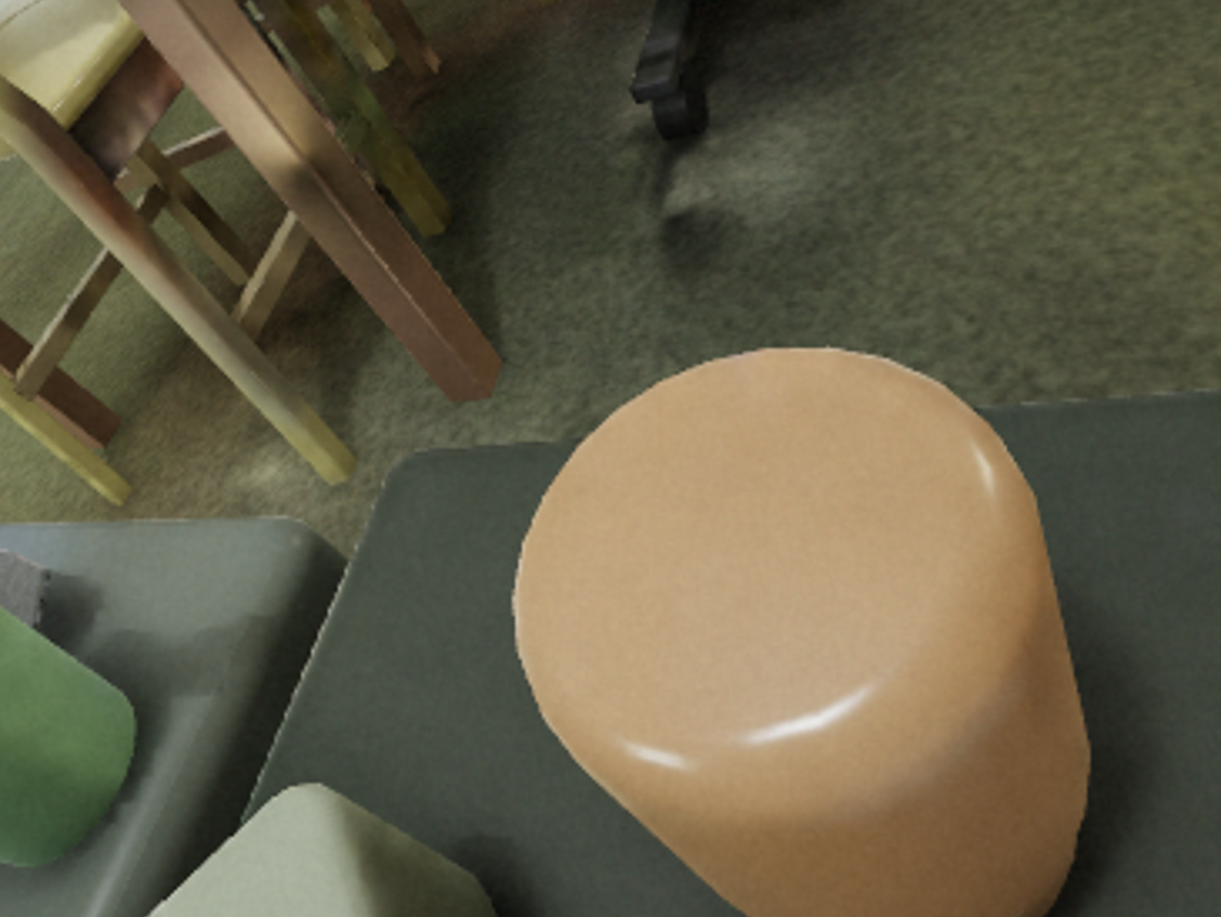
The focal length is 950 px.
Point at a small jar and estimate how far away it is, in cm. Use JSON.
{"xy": [807, 530], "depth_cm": 9.7}
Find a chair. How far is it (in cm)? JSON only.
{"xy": [102, 112], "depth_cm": 82.0}
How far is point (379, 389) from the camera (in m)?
1.09
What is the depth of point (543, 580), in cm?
11.3
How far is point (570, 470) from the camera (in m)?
0.12
